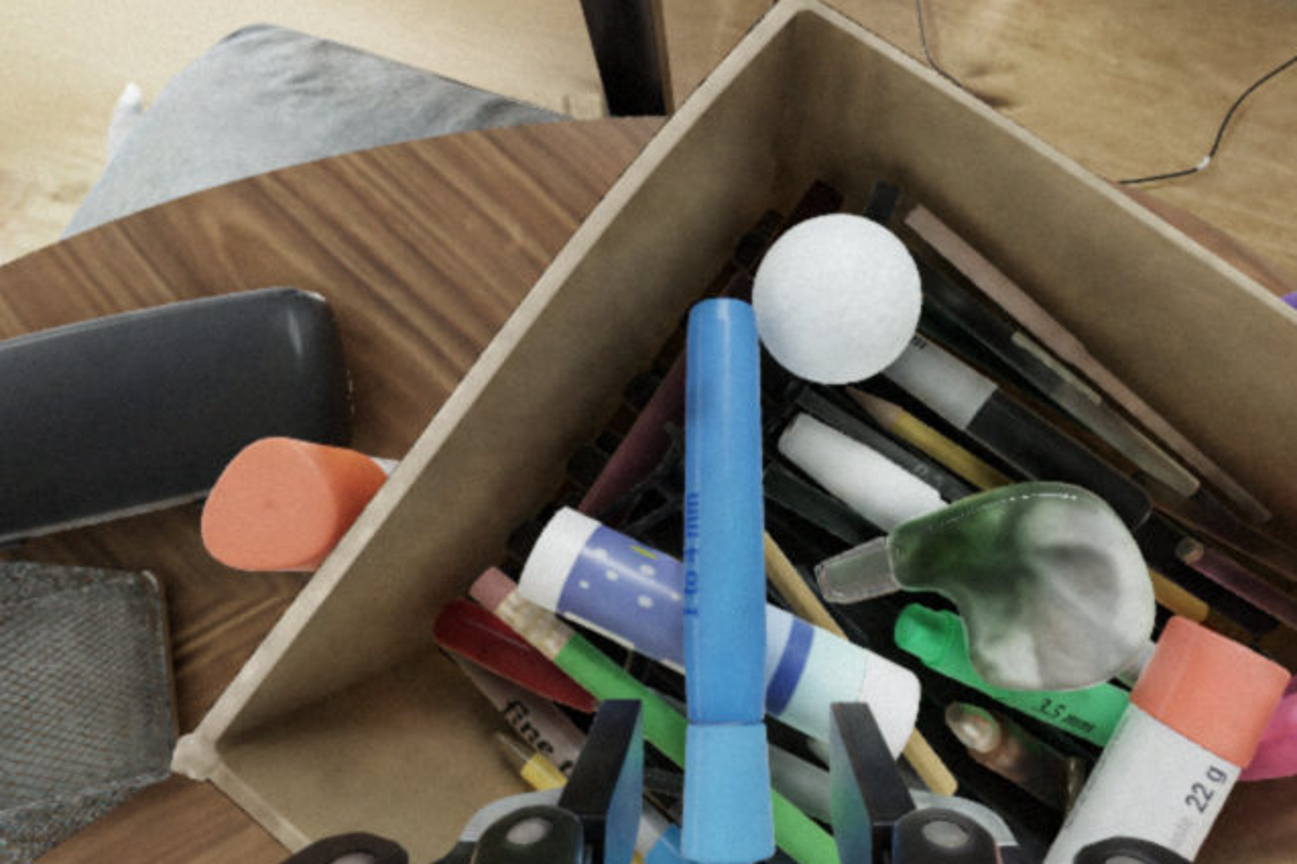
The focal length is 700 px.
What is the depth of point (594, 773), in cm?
10.0
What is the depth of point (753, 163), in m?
0.20
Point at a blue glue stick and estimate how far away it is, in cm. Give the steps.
Pixel: (592, 558)
Edge pixels: (598, 632), (641, 543)
Size in the image = √((641 − 598)² + (632 − 543)²) = 99 px
Actual size ≈ 2.2 cm
Depth = focal length × actual size ÷ size in the image = 700 × 2.2 ÷ 99 = 15.6 cm
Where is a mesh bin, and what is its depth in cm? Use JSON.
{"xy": [19, 755], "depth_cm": 22.8}
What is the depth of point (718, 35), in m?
1.32
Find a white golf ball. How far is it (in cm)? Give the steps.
Pixel: (816, 295)
Edge pixels: (836, 215), (836, 384)
Size in the image = 384 − 215 = 169 px
Actual size ≈ 4.1 cm
Depth = focal length × actual size ÷ size in the image = 700 × 4.1 ÷ 169 = 17.0 cm
